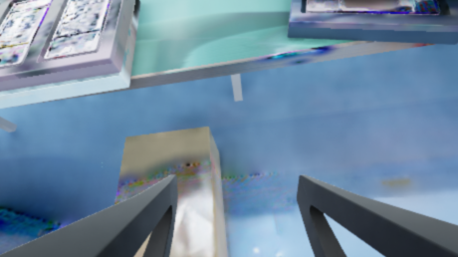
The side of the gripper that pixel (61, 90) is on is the left.
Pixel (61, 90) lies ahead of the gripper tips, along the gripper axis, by 220 millimeters.
